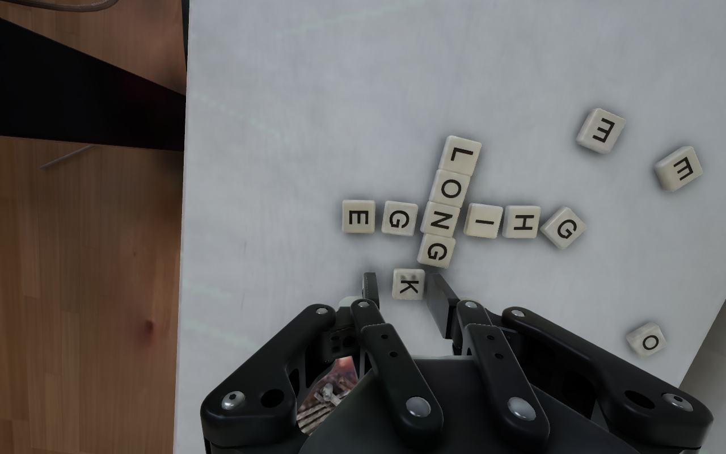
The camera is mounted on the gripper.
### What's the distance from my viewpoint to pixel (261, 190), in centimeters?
15.5 centimeters from the camera.

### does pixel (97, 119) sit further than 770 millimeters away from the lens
No

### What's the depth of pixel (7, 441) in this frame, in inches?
Somewhere near 37.2 inches.

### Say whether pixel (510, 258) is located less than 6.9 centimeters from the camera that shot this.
No

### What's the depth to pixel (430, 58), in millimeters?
I'd estimate 142 millimeters.

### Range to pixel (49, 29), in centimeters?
I'd say 66.5 centimeters.

